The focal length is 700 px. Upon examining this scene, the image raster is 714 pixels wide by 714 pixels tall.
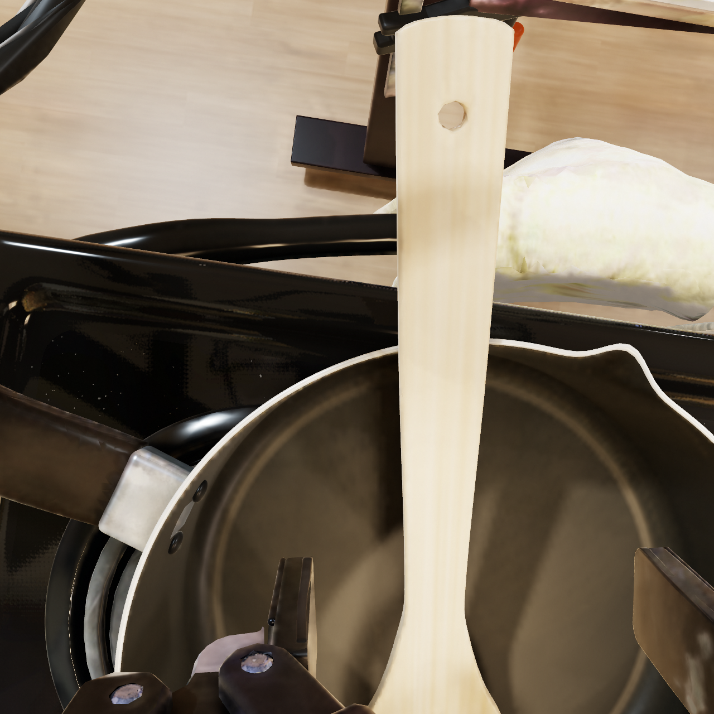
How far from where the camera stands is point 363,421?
29.0 cm

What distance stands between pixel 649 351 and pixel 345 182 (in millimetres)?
975

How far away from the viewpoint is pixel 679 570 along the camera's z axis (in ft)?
0.458

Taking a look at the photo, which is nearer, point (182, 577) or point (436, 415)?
point (436, 415)

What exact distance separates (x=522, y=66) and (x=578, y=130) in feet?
0.483

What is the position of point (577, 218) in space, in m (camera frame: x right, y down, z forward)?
(0.115, -0.072, 0.368)

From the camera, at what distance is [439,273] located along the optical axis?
7.34 inches

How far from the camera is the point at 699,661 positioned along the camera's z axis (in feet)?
0.412

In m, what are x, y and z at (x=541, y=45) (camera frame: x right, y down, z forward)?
(0.322, -0.543, 1.226)

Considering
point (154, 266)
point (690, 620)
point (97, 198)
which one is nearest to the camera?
point (690, 620)

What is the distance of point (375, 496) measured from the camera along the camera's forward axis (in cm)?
29.0

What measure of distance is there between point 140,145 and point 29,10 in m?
1.194

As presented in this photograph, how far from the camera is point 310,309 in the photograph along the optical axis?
0.301 meters

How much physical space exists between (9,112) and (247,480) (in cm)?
117.4

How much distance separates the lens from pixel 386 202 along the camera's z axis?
1.220 meters

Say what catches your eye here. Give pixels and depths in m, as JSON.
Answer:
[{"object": "dark grey ring", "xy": [95, 621], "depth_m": 0.295}, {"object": "wooden utensil", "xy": [453, 249], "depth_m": 0.184}]

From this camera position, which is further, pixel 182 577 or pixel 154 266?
pixel 154 266

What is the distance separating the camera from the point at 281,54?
47.99 inches
